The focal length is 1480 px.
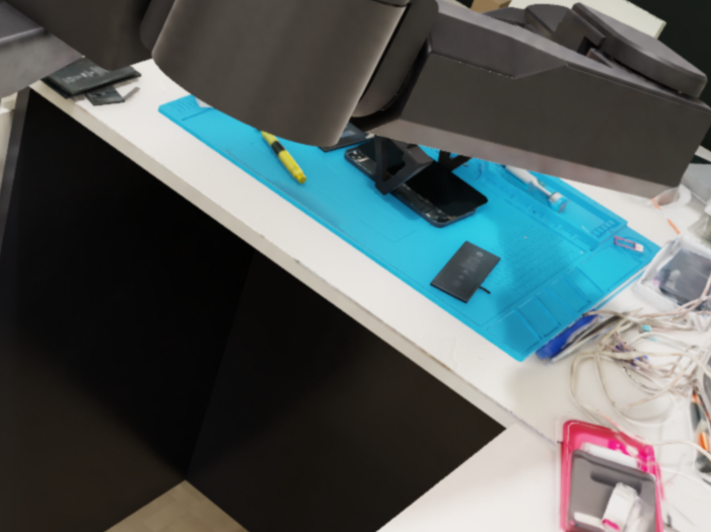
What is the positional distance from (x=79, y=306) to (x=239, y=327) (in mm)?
407

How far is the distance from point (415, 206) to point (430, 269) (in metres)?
0.095

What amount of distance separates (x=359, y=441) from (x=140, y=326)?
0.367m

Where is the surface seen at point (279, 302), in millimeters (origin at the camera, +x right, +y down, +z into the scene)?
(-109, 52, 2118)

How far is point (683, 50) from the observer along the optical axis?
5.711 feet

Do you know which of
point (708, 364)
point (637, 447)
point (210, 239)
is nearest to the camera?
point (637, 447)

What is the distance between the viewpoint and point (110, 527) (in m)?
2.248

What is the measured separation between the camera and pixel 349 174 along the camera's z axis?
1.486 meters

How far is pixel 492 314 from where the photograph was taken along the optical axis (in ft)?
4.462

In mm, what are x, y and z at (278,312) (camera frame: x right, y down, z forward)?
(-111, 67, 2126)

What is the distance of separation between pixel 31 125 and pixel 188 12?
760 mm

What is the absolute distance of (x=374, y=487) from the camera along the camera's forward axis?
6.978 ft

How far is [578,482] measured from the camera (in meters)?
1.187

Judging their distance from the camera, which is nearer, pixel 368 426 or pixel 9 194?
pixel 9 194

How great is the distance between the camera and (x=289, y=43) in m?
0.796

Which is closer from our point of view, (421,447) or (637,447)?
(637,447)

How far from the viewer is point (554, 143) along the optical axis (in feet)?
3.270
